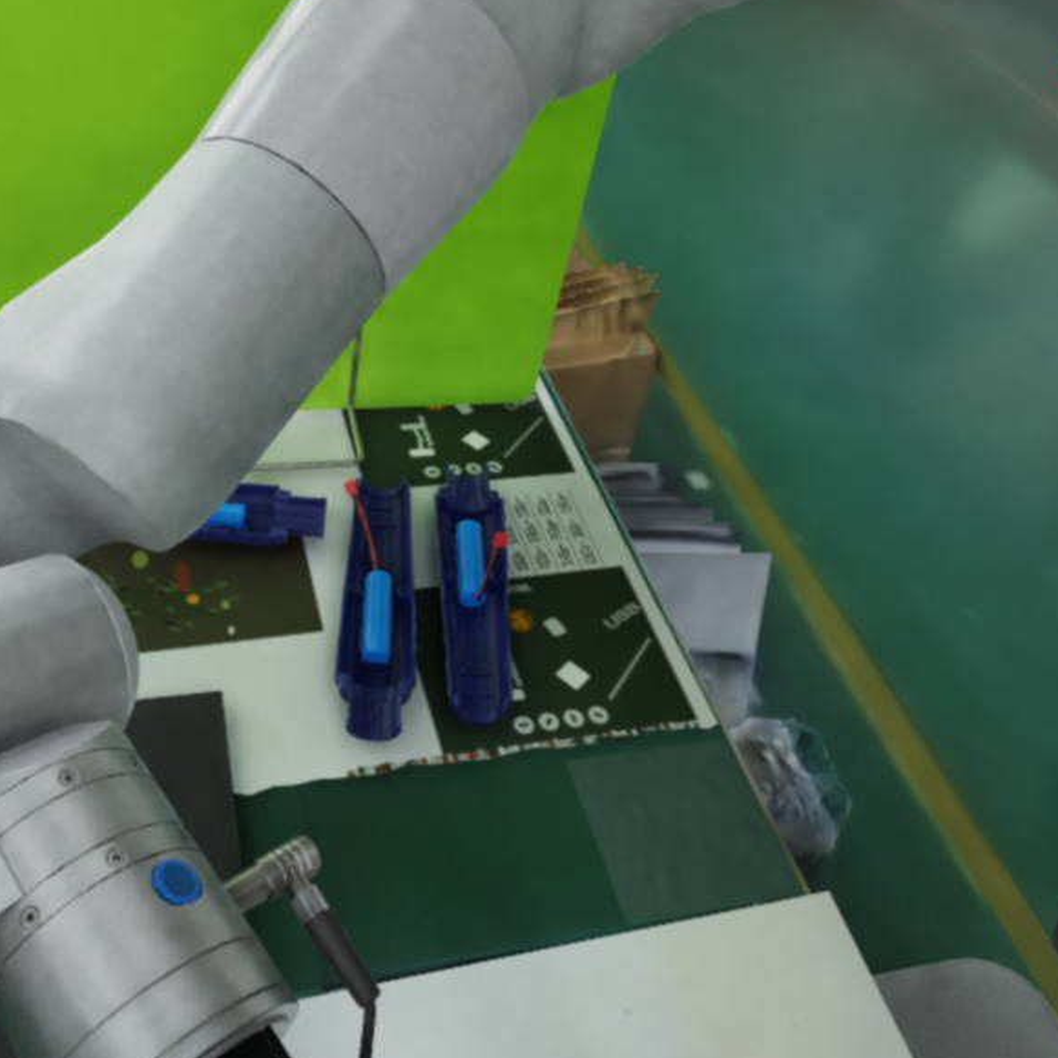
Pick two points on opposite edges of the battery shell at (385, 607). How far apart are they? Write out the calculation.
Real span ≈ 3.8 cm
Opposite edges: (341, 607), (415, 607)
Apparent span = 415 - 341 = 74 px
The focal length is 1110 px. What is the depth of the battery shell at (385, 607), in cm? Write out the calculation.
Depth = focal length · real span / apparent span = 1110 · 3.8 / 74 = 57.0 cm
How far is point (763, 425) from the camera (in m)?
1.936
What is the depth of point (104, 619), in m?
0.302
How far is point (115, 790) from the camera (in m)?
0.264
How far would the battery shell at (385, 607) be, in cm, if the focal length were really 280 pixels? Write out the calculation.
Depth = focal length · real span / apparent span = 280 · 3.8 / 74 = 14.4 cm
